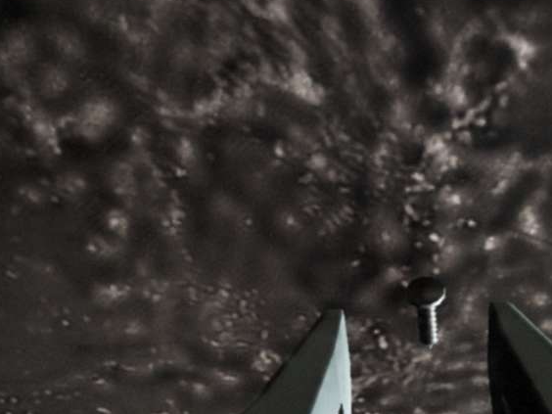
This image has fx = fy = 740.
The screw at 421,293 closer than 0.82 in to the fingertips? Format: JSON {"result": true}
